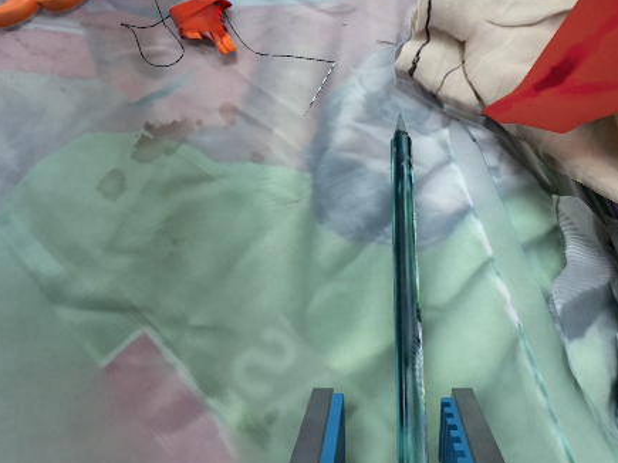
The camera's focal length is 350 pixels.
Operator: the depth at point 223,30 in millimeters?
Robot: 189 millimeters
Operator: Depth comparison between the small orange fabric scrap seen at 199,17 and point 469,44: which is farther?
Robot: The small orange fabric scrap seen at 199,17
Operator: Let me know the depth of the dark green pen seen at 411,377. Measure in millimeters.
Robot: 98 millimeters
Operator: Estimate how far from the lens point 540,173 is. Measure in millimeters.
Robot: 125 millimeters
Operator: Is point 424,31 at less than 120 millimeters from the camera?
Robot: Nope
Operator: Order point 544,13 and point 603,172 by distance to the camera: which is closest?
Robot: Point 603,172
